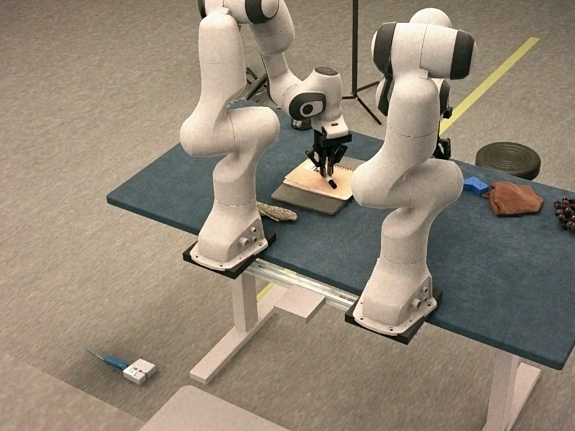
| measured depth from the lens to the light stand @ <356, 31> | 441 centimeters |
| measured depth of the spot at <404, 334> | 213 centimeters |
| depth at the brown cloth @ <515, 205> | 258 centimeters |
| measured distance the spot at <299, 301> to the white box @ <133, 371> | 97 centimeters |
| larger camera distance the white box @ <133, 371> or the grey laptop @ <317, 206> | the white box |
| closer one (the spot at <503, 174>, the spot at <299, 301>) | the spot at <299, 301> |
